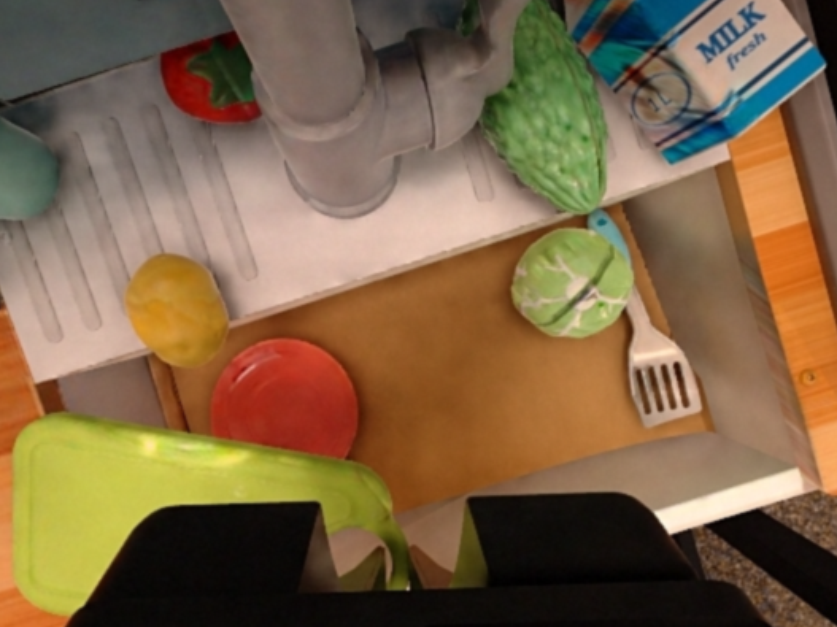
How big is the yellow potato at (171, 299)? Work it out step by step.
Actual span ≈ 4.6 cm
Opposite edges: (152, 255), (200, 365)
Apparent span = √((200 − 152)² + (365 − 255)²) = 120 px
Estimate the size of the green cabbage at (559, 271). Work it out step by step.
Actual span ≈ 5.9 cm
Opposite edges: (529, 246), (615, 320)
Apparent span = √((615 − 529)² + (320 − 246)²) = 113 px
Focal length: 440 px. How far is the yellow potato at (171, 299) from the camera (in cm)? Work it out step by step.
Depth = focal length × actual span ÷ apparent span = 440 × 4.6 ÷ 120 = 16.9 cm
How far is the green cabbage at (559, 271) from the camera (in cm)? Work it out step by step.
Depth = focal length × actual span ÷ apparent span = 440 × 5.9 ÷ 113 = 23.0 cm
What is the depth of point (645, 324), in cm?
25.6
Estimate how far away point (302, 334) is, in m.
0.292
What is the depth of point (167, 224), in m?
0.191
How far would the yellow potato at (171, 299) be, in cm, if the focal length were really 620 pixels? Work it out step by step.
Depth = focal length × actual span ÷ apparent span = 620 × 4.6 ÷ 120 = 23.8 cm
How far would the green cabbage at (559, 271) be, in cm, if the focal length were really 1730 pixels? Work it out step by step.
Depth = focal length × actual span ÷ apparent span = 1730 × 5.9 ÷ 113 = 90.3 cm
